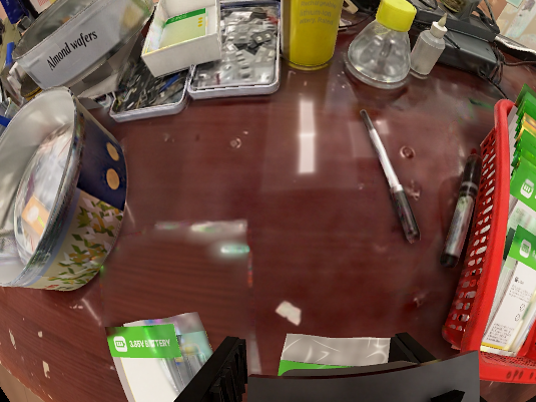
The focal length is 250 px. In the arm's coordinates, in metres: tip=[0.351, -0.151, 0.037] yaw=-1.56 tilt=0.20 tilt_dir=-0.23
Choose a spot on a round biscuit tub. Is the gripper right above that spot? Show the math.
Round biscuit tub: pixel (89, 211)
Spot straight below the gripper: (307, 331)
Error right in the picture ≈ -0.183 m
Error up in the picture ≈ 0.082 m
Picture right, in the arm's axes = (cos(yaw), sin(yaw)) = (cos(-1.56), sin(-1.56)) = (0.011, -1.000)
Picture up, in the arm's axes = (-sin(yaw), cos(yaw)) = (1.000, 0.011)
Move = error right × picture right + error up × picture up = -0.183 × (0.011, -1.000) + 0.082 × (1.000, 0.011) = (0.080, 0.184) m
Goal = tip + move = (0.351, -0.151) + (0.080, 0.184) = (0.431, 0.033) m
Length of the move = √(0.080² + 0.184²) = 0.201 m
Lined up (within 0.02 m)? 0.201 ≥ 0.02, so no
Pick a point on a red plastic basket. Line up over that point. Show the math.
Red plastic basket: pixel (491, 270)
Spot straight below the gripper: (307, 331)
Error right in the picture ≈ 0.126 m
Error up in the picture ≈ 0.040 m
Picture right, in the arm's axes = (cos(yaw), sin(yaw)) = (cos(-1.56), sin(-1.56)) = (0.011, -1.000)
Picture up, in the arm's axes = (-sin(yaw), cos(yaw)) = (1.000, 0.011)
Move = error right × picture right + error up × picture up = 0.126 × (0.011, -1.000) + 0.040 × (1.000, 0.011) = (0.041, -0.126) m
Goal = tip + move = (0.351, -0.151) + (0.041, -0.126) = (0.392, -0.277) m
Length of the move = √(0.041² + (-0.126)²) = 0.133 m
Lined up to begin with (within 0.02 m)? 0.133 ≥ 0.02, so no
